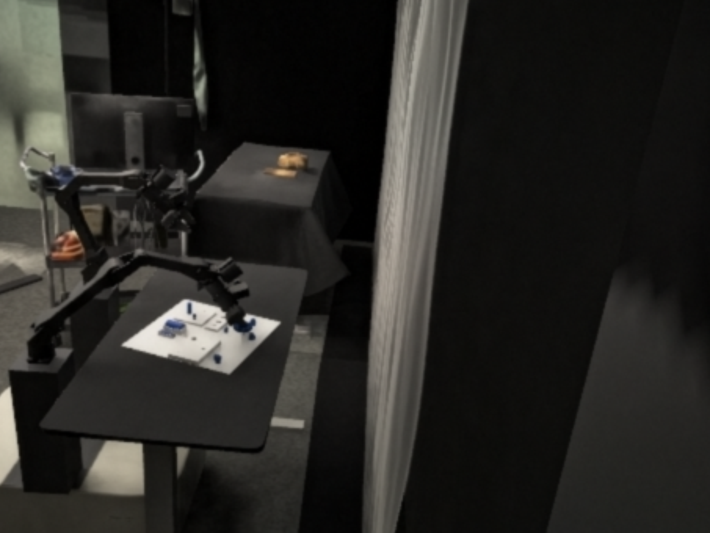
Tell me whether the monitor located at (138, 137) is closer to the camera than the white task board located at (199, 344).
Answer: No.
Tell me whether point (237, 284) is closer to the camera than point (325, 485).
Answer: Yes.
Tell me whether point (39, 188) is closer to the camera than point (43, 398).
Answer: No.
